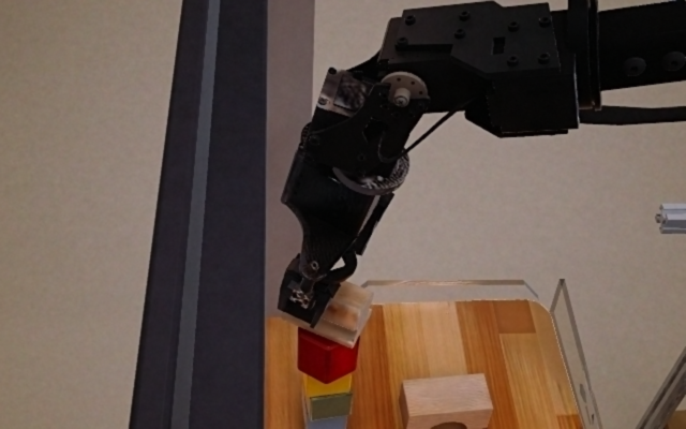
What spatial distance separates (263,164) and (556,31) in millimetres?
140

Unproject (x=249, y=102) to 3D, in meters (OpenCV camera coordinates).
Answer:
(-0.033, -0.040, 0.304)

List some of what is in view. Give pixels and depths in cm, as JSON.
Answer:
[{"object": "red block", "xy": [324, 352], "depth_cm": 51.7}, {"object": "natural wood arch", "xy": [470, 389], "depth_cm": 61.4}, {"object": "green block", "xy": [316, 413], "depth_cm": 58.4}]

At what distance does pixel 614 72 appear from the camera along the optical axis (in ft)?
1.126

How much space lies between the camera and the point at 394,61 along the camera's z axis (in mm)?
360

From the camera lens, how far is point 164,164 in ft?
0.771

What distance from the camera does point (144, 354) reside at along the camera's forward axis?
194mm

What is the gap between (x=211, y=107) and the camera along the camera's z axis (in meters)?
0.297

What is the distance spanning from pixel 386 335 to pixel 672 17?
0.397 m

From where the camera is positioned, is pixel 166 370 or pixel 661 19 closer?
pixel 166 370

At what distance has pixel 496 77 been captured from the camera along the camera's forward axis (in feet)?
1.093

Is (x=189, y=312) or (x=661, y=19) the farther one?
(x=661, y=19)

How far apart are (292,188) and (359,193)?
40mm

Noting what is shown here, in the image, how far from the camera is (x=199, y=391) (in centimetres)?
22.5

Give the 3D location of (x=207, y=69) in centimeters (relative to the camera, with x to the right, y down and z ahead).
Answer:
(-4.5, -4.8, 28.1)

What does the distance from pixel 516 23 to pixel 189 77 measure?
0.149 meters

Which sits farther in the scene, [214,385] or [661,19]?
[661,19]

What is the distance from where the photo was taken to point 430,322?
0.689 m
